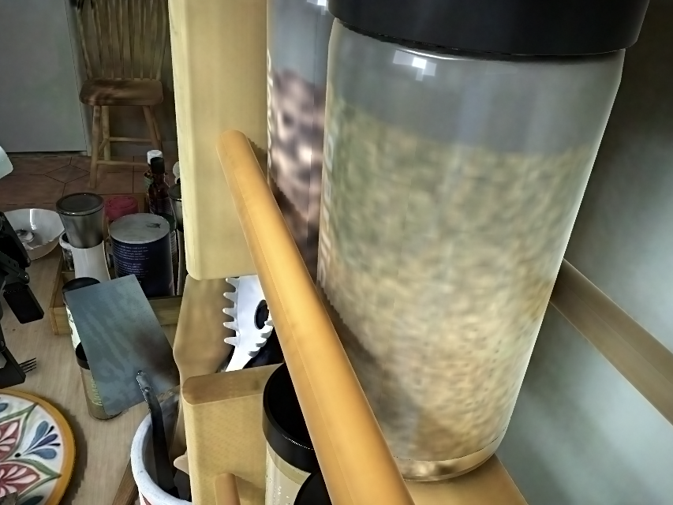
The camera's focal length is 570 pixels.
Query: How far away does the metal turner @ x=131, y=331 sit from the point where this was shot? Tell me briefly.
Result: Maybe 523 millimetres.
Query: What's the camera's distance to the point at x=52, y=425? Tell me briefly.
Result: Somewhere near 690 millimetres.
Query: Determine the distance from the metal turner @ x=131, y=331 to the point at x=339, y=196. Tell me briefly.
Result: About 476 millimetres apart.
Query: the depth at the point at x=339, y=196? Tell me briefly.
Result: Looks like 94 millimetres.
